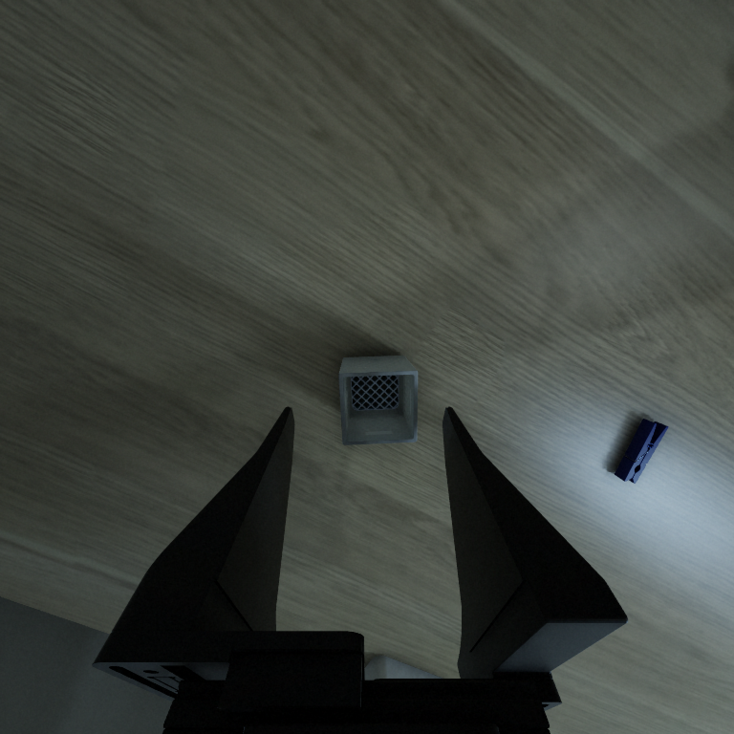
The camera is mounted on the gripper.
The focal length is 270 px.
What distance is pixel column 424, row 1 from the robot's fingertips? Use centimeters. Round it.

Close to 20 cm.

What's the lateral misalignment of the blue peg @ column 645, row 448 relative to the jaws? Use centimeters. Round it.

Something like 19 cm right.

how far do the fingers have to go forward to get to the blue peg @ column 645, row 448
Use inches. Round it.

Around 1 in to go.

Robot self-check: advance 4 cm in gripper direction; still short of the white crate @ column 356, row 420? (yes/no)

No

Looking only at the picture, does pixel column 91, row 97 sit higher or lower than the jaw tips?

In the picture, pixel column 91, row 97 appears higher than the jaw tips.

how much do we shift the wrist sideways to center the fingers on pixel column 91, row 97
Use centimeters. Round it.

Just about 14 cm left.

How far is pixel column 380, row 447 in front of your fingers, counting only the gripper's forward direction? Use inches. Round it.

Close to 1 in.

